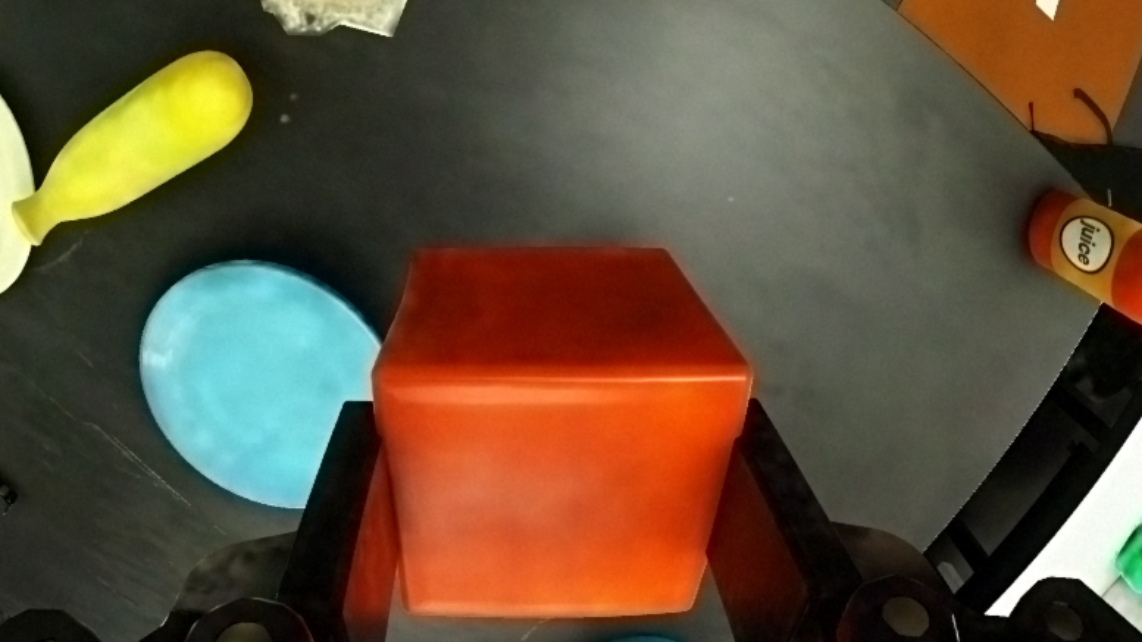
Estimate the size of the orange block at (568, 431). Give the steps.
Actual span ≈ 4.6 cm
Opposite edges: (376, 431), (742, 431)
Apparent span = 742 - 376 = 366 px
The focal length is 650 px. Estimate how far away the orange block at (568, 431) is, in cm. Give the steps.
Distance = focal length * actual span / apparent span = 650 * 4.6 / 366 = 8.2 cm
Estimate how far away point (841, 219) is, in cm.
19.8
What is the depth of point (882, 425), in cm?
23.1
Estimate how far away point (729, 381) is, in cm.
7.4
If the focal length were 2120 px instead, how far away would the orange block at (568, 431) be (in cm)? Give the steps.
Distance = focal length * actual span / apparent span = 2120 * 4.6 / 366 = 26.6 cm
